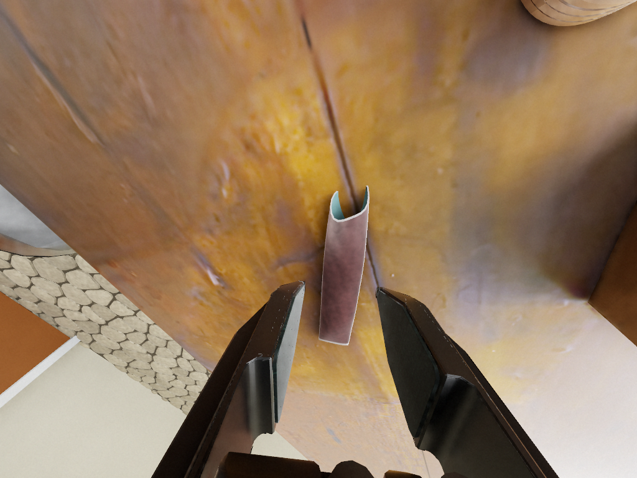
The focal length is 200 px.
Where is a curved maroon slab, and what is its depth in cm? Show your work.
Location: (343, 302)
Edge pixels: (323, 262), (363, 266)
Span in the image = √((363 - 323)² + (266 - 262)²) = 40 px
Physical span ≈ 2.1 cm
Distance from the camera = focal length · physical span / span in the image = 200 · 2.1 / 40 = 10.5 cm
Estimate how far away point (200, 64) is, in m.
0.071
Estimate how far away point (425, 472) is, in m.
0.289
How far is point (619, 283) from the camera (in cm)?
9.2
